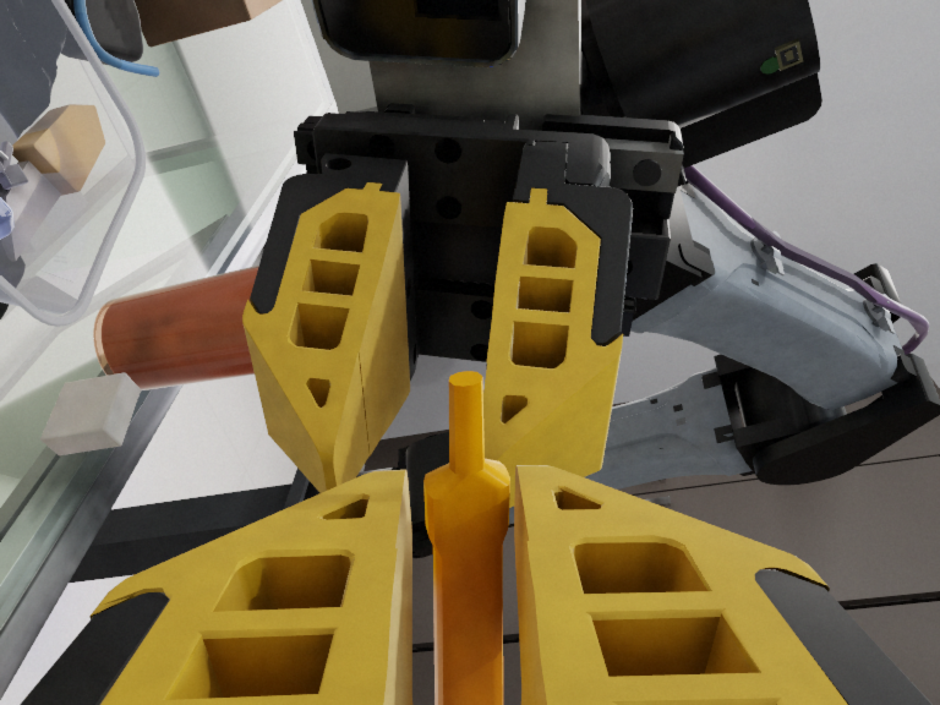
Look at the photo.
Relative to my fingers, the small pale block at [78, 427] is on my left.
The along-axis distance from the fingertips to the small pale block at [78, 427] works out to 0.202 m.
